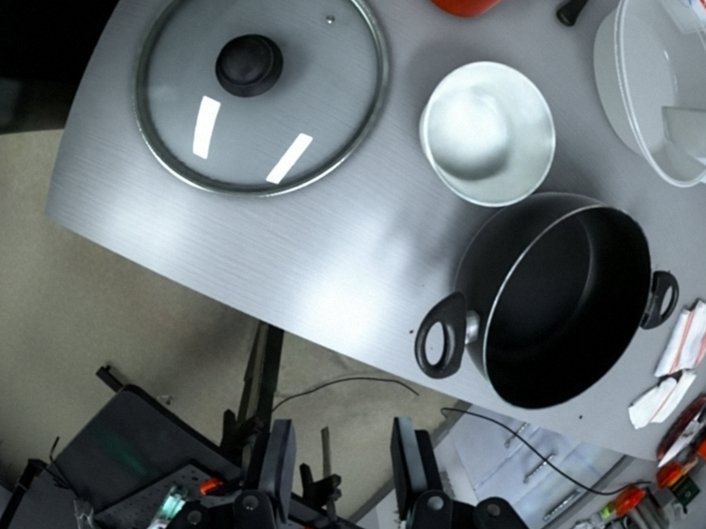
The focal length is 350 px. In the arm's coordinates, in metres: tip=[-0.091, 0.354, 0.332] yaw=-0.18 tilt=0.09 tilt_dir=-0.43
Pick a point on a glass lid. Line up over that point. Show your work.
Glass lid: at (256, 121)
Going straight down, the gripper lands at: (322, 249)
Offset right in the picture ≈ -0.056 m
Offset up in the picture ≈ 0.131 m
Picture right, in the arm's axes = (cos(yaw), sin(yaw)) = (cos(-0.18), sin(-0.18)) = (0.984, -0.179)
Picture up, in the arm's axes = (-sin(yaw), cos(yaw)) = (0.179, 0.984)
Move = offset right × picture right + offset up × picture up = -0.056 × (0.984, -0.179) + 0.131 × (0.179, 0.984) = (-0.032, 0.139) m
New position = tip + move = (-0.091, 0.354) + (-0.032, 0.139) = (-0.123, 0.493) m
Distance to move = √((-0.032)² + 0.139²) = 0.143 m
Lined up before moving (within 0.02 m)? 0.143 ≥ 0.02, so no
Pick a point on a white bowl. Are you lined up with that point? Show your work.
White bowl: at (483, 141)
Going straight down, the gripper lands at: (322, 249)
Offset right in the picture ≈ 0.165 m
Offset up in the picture ≈ 0.120 m
Picture right, in the arm's axes = (cos(yaw), sin(yaw)) = (cos(-0.18), sin(-0.18)) = (0.984, -0.179)
Picture up, in the arm's axes = (-sin(yaw), cos(yaw)) = (0.179, 0.984)
Move = offset right × picture right + offset up × picture up = 0.165 × (0.984, -0.179) + 0.120 × (0.179, 0.984) = (0.184, 0.089) m
New position = tip + move = (-0.091, 0.354) + (0.184, 0.089) = (0.093, 0.443) m
Distance to move = √(0.184² + 0.089²) = 0.204 m
Lined up (within 0.02 m)? 0.204 ≥ 0.02, so no
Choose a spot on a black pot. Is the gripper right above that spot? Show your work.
Black pot: at (523, 273)
Going straight down, the gripper lands at: (322, 249)
Offset right in the picture ≈ 0.244 m
Offset up in the picture ≈ -0.031 m
Picture right, in the arm's axes = (cos(yaw), sin(yaw)) = (cos(-0.18), sin(-0.18)) = (0.984, -0.179)
Picture up, in the arm's axes = (-sin(yaw), cos(yaw)) = (0.179, 0.984)
Move = offset right × picture right + offset up × picture up = 0.244 × (0.984, -0.179) + (-0.031) × (0.179, 0.984) = (0.235, -0.074) m
New position = tip + move = (-0.091, 0.354) + (0.235, -0.074) = (0.144, 0.280) m
Distance to move = √(0.235² + (-0.074)²) = 0.246 m
Lined up (within 0.02 m)? 0.246 ≥ 0.02, so no
